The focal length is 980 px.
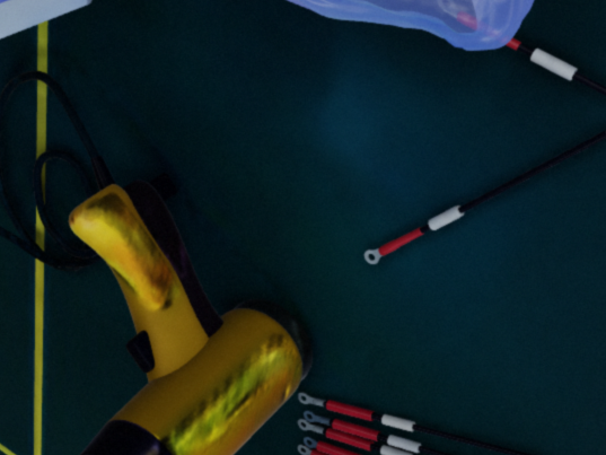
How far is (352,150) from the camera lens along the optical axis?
2.110 feet

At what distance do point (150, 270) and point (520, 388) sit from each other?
0.870 feet

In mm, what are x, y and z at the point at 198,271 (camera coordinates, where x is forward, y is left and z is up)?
(779, 83, -35)

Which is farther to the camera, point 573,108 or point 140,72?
point 140,72

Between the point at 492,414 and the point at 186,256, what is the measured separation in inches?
9.59

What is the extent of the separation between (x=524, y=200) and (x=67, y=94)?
1.226ft

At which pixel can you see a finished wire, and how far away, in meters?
(448, 217), 0.617 meters

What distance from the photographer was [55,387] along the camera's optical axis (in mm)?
973

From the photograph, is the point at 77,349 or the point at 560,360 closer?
the point at 560,360

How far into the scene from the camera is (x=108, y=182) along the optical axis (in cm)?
70.9

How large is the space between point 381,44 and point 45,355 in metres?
0.525

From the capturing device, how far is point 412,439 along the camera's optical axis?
28.95 inches

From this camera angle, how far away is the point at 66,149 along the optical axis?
0.799m

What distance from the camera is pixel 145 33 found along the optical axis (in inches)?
27.32

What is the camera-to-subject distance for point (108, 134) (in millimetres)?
763

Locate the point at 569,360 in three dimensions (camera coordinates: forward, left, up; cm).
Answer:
(62.7, -16.8, -8.4)

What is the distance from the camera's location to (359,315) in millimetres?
707

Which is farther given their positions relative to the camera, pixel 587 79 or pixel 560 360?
pixel 560 360
